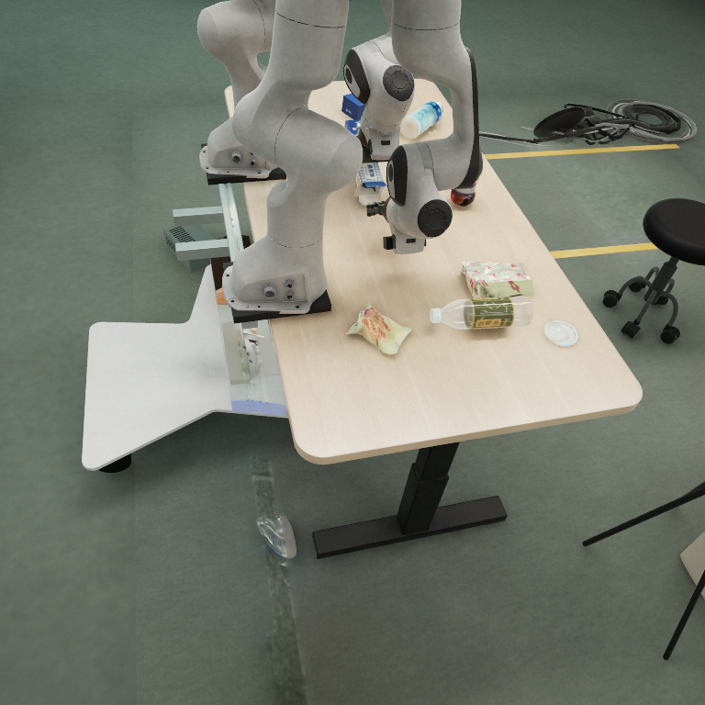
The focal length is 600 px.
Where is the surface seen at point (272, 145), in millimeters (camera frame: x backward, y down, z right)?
(-1004, -348, -135)

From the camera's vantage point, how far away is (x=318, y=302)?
1.246 metres

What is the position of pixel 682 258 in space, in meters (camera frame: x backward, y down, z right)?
(-1.948, -0.307, 1.076)

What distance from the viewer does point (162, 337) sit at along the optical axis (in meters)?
1.869

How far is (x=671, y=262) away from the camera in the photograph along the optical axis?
2.128 m

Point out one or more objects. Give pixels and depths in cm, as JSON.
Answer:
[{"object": "clear water bottle", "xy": [487, 318], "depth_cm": 121.7}, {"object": "light blue bottle", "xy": [430, 110], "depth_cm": 176.6}, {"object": "shiny floral snack pack", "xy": [504, 282], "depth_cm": 131.5}, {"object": "green snack bag", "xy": [386, 339], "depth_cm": 120.0}]

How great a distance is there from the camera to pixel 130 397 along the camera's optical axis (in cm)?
171.0

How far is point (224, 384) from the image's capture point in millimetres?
1766

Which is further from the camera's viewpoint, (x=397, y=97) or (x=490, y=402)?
(x=397, y=97)

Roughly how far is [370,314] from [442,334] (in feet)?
0.525

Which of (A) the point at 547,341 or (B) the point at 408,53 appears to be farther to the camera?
(A) the point at 547,341

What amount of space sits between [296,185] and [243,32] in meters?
0.508

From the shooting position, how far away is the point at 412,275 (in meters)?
1.356

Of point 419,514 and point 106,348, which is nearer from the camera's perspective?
point 419,514

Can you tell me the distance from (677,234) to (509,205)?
748mm

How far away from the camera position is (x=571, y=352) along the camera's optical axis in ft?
4.056

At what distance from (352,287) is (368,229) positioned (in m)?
0.215

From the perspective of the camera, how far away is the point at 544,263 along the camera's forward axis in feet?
4.666
